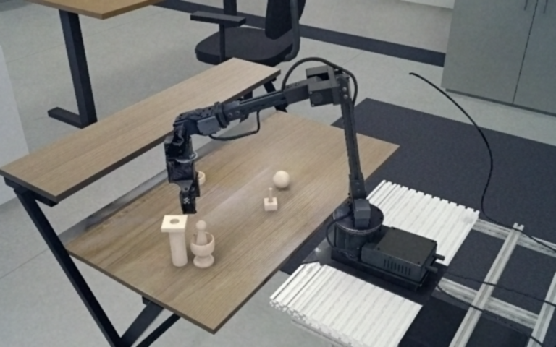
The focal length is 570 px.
I'm trying to tell which is farther from the camera, the surface at x=213, y=92 or the wooden cup at x=205, y=253.
surface at x=213, y=92
Is the surface at x=122, y=9 further away from the camera than the square tile at x=182, y=220? Return a boolean.
True
The surface at x=136, y=3 is further than the surface at x=409, y=236 by how much in metres? Leave out the unit.
1.623
Quick one: depth of the pale wooden cylinder at x=174, y=237 in metres? Leave out the unit.
1.092
What's the distance to the surface at x=228, y=256 from the camera position in metres? Leave out the unit.
1.154
